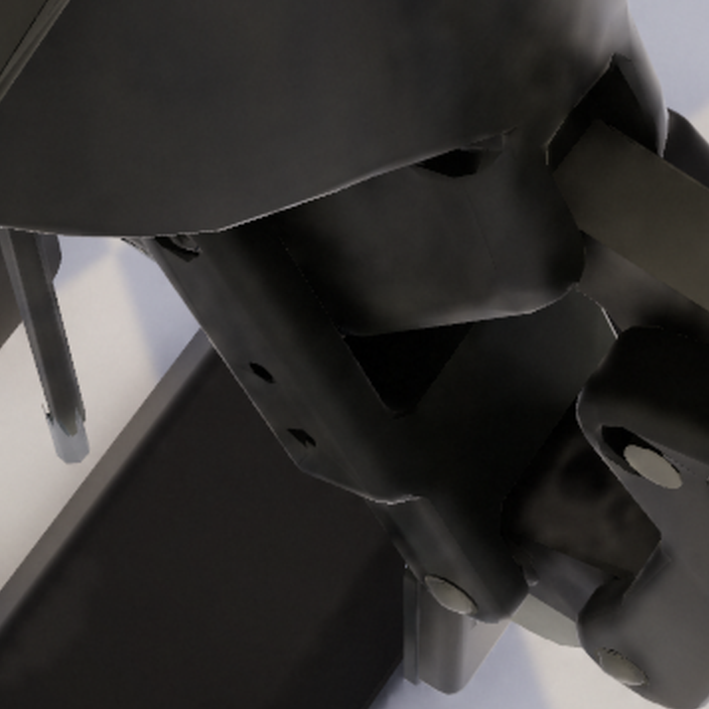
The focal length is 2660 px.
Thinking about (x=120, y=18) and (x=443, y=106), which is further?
(x=443, y=106)

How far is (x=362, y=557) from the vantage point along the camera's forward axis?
1.009ft

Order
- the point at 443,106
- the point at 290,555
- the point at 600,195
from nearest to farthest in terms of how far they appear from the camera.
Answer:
the point at 443,106 < the point at 600,195 < the point at 290,555

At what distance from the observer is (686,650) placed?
22.7 centimetres

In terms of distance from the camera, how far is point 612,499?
24.3 cm

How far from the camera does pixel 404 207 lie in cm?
19.6

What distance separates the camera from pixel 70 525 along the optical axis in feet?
1.031

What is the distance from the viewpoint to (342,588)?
1.004ft

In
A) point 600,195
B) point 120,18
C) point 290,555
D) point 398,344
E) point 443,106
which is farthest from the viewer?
point 290,555

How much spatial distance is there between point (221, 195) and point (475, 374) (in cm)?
6.6

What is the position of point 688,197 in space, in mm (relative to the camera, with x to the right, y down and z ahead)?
(25, -12, 199)

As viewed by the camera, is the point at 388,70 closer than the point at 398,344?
Yes

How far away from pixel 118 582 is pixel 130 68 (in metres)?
0.157

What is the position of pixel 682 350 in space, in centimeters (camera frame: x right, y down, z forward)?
(2.4, 0.0, 19.7)

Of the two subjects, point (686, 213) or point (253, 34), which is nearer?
point (253, 34)

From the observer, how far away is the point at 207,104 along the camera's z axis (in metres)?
0.161

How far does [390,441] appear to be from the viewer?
0.744 feet

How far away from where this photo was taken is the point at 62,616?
30.5 centimetres

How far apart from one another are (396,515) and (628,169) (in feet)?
0.176

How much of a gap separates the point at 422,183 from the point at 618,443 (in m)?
0.028

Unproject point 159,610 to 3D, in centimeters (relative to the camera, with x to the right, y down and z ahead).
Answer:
(-2.2, 2.9, 30.5)

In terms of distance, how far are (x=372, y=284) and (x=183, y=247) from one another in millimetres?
15

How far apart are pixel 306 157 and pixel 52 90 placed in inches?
0.73
